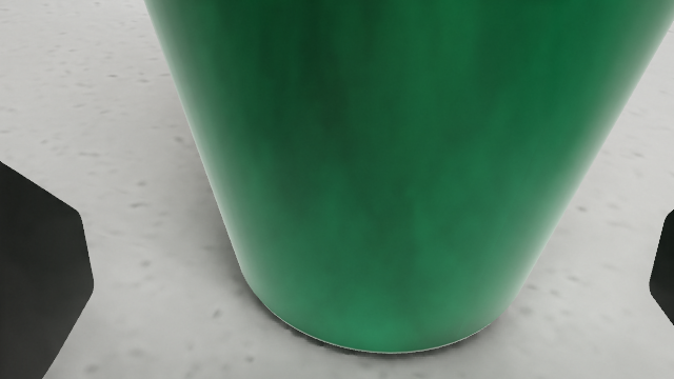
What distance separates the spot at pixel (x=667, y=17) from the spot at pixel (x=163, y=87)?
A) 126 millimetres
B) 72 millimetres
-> A) 126 millimetres
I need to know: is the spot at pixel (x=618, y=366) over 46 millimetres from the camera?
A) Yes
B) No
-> A) Yes
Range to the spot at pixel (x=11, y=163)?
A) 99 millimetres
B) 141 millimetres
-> B) 141 millimetres
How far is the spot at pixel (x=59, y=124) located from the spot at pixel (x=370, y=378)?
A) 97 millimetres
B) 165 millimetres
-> A) 97 millimetres
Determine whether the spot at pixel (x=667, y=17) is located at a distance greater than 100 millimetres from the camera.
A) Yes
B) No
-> B) No
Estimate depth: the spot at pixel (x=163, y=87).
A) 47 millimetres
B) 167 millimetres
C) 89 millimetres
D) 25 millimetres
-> B) 167 millimetres
